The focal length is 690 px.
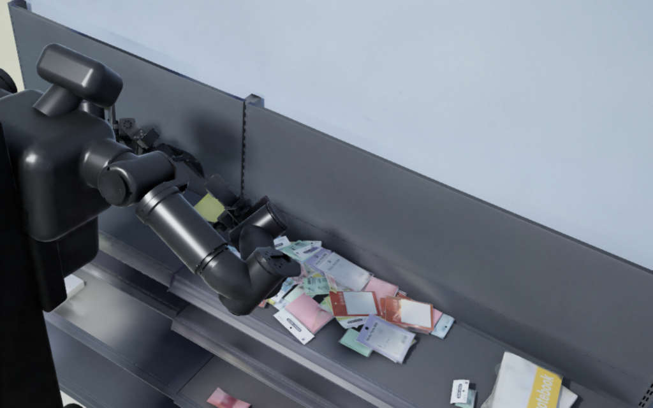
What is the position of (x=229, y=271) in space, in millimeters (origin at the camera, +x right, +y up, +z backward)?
(-177, -125, -1269)

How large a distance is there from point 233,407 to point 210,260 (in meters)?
1.005

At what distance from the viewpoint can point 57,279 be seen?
1463mm

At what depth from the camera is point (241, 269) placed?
4.207ft

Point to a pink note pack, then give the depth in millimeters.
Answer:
(289, 313), 1773 millimeters

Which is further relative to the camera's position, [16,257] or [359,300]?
[359,300]

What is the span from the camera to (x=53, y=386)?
163.4cm

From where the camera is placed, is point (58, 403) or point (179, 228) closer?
point (179, 228)

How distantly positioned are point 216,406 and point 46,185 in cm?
109.6

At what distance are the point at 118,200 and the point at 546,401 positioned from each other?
1.065 meters

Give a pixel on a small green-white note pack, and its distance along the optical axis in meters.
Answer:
(460, 386), 1.642 meters

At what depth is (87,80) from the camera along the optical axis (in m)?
1.341

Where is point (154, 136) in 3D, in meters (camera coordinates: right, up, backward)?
(-0.435, 0.171, -1.745)

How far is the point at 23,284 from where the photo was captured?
1405mm

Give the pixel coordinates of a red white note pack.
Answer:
(354, 305)

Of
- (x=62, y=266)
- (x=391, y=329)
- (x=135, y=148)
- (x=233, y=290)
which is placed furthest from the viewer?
(x=135, y=148)

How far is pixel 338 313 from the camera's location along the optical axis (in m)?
1.765

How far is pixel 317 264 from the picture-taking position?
74.55 inches

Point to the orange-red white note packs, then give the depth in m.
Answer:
[412, 313], 1.804 m

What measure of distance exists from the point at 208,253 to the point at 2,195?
38.9 centimetres

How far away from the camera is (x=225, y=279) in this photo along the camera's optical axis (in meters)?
1.268

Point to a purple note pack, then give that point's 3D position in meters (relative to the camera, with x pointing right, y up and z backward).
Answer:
(323, 254), at (-0.008, -0.142, -1.932)
